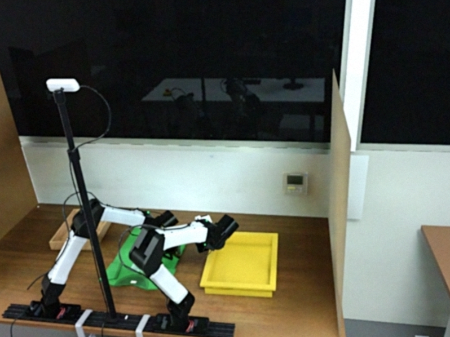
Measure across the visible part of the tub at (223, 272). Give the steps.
Real size: about 29.2 cm
Opposite edges: (206, 262), (276, 265)
Apparent size = sqrt((276 - 206)^2 + (265 - 262)^2) = 70 px
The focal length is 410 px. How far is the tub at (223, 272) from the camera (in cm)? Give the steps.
Depth = focal length * real size / apparent size = 410 * 29.2 / 70 = 171.0 cm
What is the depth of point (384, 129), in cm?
187.0
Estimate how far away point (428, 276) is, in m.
2.195
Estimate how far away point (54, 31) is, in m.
1.911
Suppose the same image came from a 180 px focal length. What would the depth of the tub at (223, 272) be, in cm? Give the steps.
Depth = focal length * real size / apparent size = 180 * 29.2 / 70 = 75.1 cm
